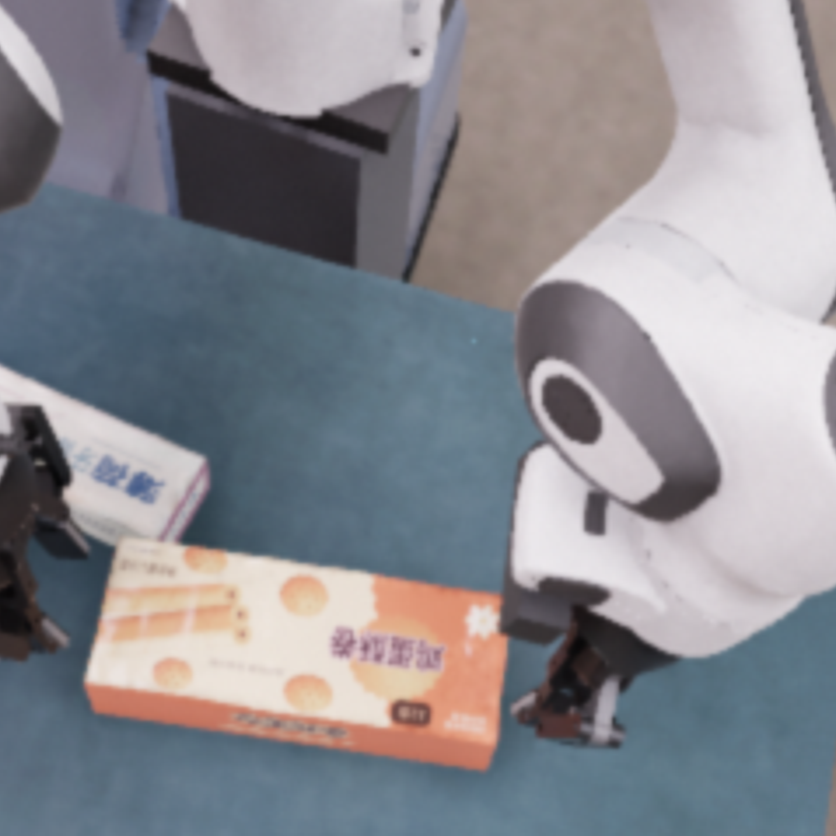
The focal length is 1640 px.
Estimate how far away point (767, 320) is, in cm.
63.5
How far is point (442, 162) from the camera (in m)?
1.791
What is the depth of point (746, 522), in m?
0.652
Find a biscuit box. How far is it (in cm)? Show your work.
Position in the image: (407, 704)
Opposite edges: (99, 622), (502, 683)
Size in the image = √((502 − 99)² + (683 − 622)²) = 408 px
Physical size ≈ 22.4 cm
Depth = focal length × physical size ÷ size in the image = 1640 × 22.4 ÷ 408 = 90.0 cm
